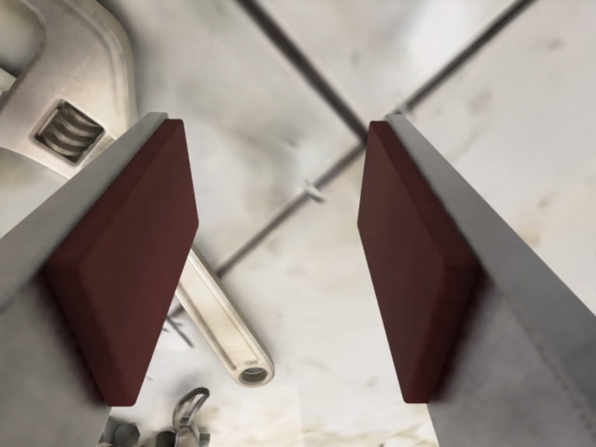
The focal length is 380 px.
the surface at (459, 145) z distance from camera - 15 cm.
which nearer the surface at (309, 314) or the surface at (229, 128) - The surface at (229, 128).
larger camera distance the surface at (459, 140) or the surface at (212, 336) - The surface at (212, 336).
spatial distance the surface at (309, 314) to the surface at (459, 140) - 11 cm.
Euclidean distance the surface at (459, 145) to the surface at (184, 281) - 13 cm.
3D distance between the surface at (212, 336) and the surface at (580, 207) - 18 cm.
